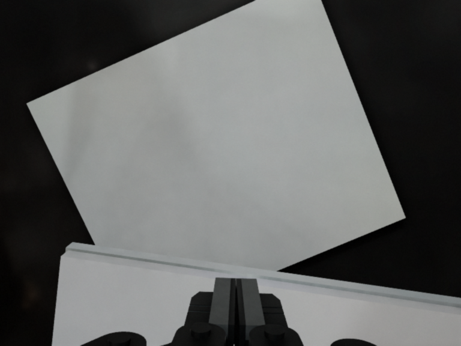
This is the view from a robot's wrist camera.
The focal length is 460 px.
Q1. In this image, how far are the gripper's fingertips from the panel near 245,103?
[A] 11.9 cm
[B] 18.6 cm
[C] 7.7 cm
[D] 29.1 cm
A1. D

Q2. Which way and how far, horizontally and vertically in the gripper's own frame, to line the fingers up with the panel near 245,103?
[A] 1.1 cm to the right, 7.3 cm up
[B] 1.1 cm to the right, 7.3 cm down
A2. A

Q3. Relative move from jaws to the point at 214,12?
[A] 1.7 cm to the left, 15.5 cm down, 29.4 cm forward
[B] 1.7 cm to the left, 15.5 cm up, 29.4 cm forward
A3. B

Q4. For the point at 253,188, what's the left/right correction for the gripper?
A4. 1.8 cm to the right.

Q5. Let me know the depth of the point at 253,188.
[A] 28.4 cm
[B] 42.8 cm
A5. B

